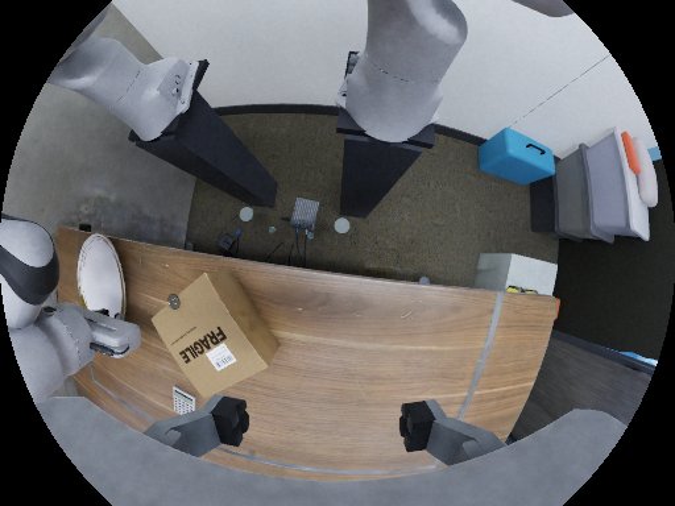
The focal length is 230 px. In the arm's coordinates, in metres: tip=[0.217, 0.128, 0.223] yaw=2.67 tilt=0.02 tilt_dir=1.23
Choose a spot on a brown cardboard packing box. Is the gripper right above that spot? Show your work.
Brown cardboard packing box: pixel (241, 347)
Spot straight below the gripper: (332, 297)
Gap right in the picture ≈ -0.123 m
Gap up in the picture ≈ -0.057 m
Picture right, in the arm's axes = (cos(yaw), sin(yaw)) = (cos(2.67), sin(2.67)) = (-0.891, 0.454)
Picture up, in the arm's axes = (-sin(yaw), cos(yaw)) = (-0.454, -0.891)
Move = gap right × picture right + gap up × picture up = -0.123 × (-0.891, 0.454) + (-0.057) × (-0.454, -0.891) = (0.135, -0.005) m
Goal = tip + move = (0.217, 0.128) + (0.135, -0.005) = (0.352, 0.123) m
Length of the move = √(0.135² + (-0.005)²) = 0.135 m
Lined up (within 0.02 m)? 0.135 ≥ 0.02, so no
